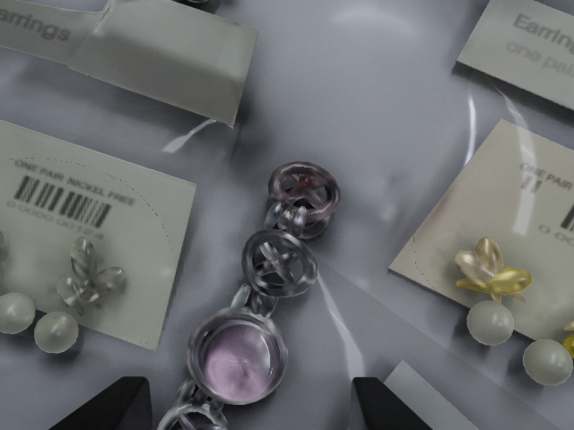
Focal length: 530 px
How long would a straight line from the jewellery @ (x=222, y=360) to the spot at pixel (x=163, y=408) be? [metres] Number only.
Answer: 0.020
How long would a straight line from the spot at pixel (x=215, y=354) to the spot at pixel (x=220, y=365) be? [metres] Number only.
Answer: 0.002
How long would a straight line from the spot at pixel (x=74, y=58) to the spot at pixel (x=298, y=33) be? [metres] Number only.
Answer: 0.046
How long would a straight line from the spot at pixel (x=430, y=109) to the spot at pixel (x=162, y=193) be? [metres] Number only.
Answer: 0.057
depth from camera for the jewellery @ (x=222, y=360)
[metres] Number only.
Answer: 0.099
